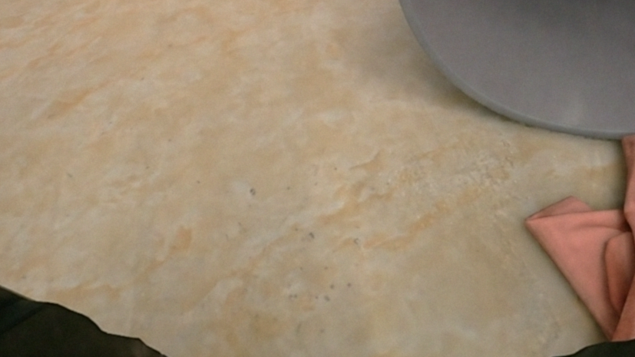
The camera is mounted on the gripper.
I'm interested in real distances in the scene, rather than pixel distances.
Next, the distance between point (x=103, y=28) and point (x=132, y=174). The distance is about 8.7 inches.
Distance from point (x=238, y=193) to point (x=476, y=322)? Around 6.8 inches, point to point.
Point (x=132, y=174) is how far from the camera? Somewhere near 12.7 inches.
